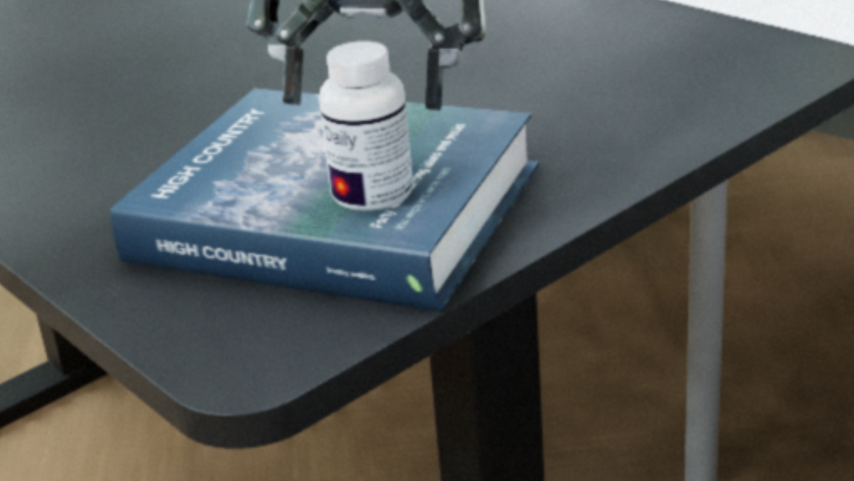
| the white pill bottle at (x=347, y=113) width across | 5 centimetres. |
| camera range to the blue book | 83 centimetres. |
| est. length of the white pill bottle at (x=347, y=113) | 8 centimetres. |
